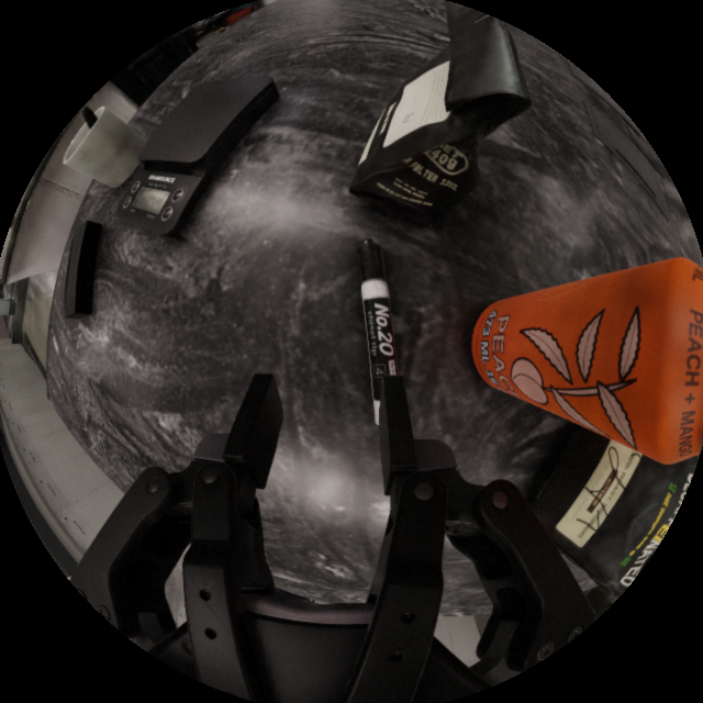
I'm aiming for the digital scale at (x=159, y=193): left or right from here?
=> left
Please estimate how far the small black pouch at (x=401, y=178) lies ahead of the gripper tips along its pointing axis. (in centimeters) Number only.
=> 9.8
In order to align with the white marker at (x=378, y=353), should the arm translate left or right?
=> right
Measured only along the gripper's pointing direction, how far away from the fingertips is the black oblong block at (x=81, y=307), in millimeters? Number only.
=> 98
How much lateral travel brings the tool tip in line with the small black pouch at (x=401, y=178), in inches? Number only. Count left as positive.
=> -1.6
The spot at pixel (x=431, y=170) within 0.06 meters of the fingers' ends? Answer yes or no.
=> No.
